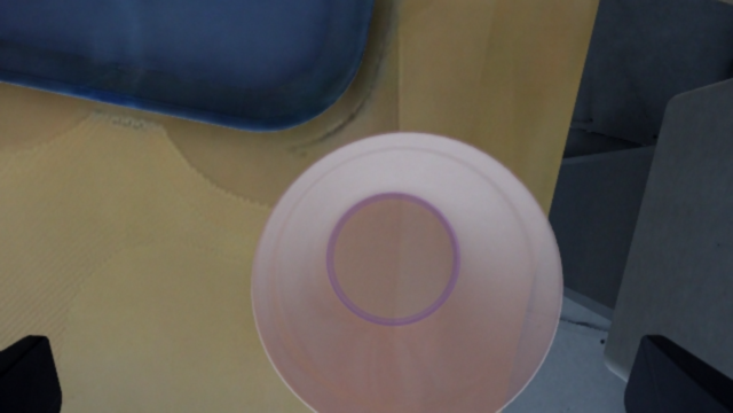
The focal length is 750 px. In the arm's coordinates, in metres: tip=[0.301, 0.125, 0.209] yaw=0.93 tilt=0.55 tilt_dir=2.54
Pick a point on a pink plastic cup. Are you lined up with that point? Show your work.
Pink plastic cup: pixel (467, 241)
Going straight down, the gripper lands at: (353, 271)
Offset right in the image ≈ 0.037 m
Offset up in the image ≈ 0.012 m
Image right, in the arm's axes = (cos(yaw), sin(yaw)) = (cos(0.93), sin(0.93)) = (0.598, 0.802)
Image up, in the arm's axes = (-sin(yaw), cos(yaw)) = (-0.802, 0.598)
Move = offset right · image right + offset up · image up = 0.037 · (0.598, 0.802) + 0.012 · (-0.802, 0.598) = (0.013, 0.037) m
Target = tip + move = (0.301, 0.125) + (0.013, 0.037) = (0.314, 0.162) m
Length of the move = √(0.013² + 0.037²) = 0.039 m
Lined up (within 0.02 m)? 0.039 ≥ 0.02, so no
